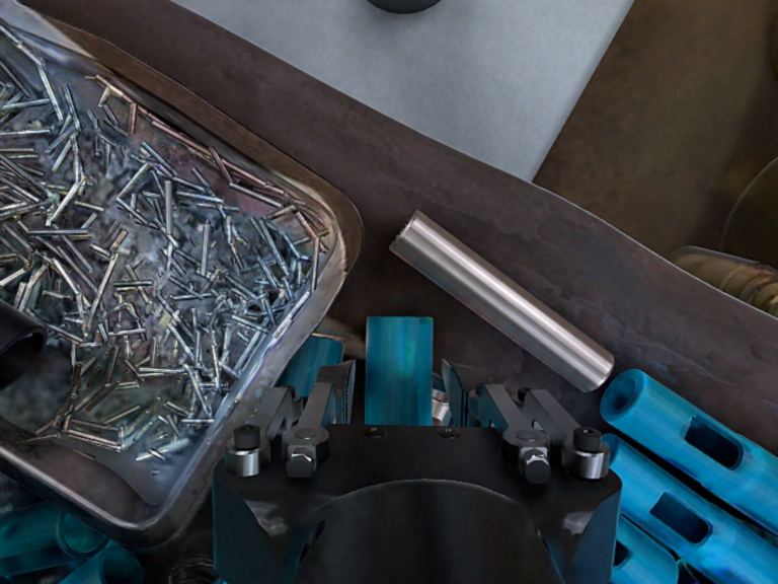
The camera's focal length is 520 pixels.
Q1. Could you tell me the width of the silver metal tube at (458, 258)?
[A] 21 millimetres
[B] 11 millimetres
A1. [A]

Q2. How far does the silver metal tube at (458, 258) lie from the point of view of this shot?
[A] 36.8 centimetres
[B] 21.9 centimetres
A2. [B]

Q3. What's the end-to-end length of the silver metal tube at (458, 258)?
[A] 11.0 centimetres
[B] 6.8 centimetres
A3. [A]

